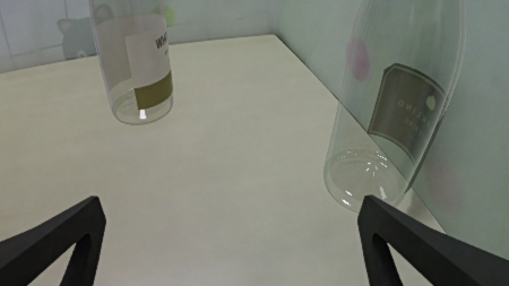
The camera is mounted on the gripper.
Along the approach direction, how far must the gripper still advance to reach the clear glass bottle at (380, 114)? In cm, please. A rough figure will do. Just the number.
7
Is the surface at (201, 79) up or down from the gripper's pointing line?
down
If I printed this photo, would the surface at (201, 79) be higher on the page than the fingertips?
yes
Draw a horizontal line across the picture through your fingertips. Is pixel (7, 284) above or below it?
below
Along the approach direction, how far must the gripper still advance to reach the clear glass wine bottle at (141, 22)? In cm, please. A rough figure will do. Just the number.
19
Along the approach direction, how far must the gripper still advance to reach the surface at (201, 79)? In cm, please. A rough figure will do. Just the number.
30
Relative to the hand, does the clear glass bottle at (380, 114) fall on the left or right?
right
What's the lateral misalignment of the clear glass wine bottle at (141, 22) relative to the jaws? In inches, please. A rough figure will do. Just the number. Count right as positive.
-3
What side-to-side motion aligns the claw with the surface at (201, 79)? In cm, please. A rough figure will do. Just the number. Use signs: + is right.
-4
